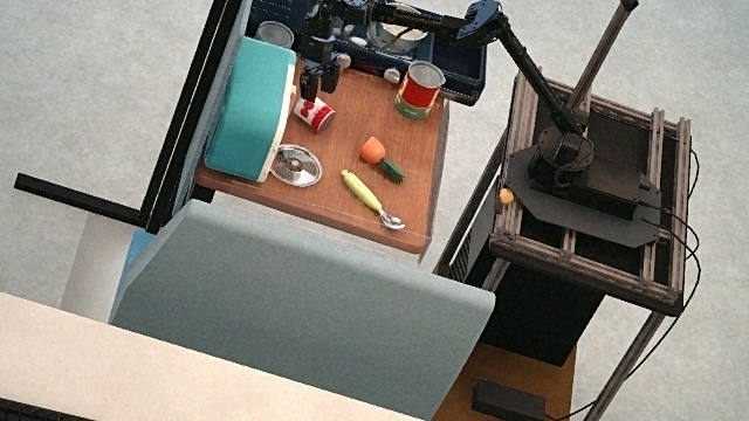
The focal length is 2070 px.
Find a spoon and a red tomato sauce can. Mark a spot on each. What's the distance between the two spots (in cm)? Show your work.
Spoon: at (349, 177), depth ≈ 348.9 cm
Red tomato sauce can: at (425, 83), depth ≈ 362.6 cm
Offset across the image ≈ 21.2 cm
Depth offset = 362.6 - 348.9 = 13.7 cm
Straight-line distance = √(offset across the image² + depth offset²) = √(21.2² + 13.7²) = 25.2 cm
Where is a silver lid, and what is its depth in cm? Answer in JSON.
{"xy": [296, 166], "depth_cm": 348.3}
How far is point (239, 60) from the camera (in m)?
3.393
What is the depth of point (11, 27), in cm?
452.9
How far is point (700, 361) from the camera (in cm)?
449.8
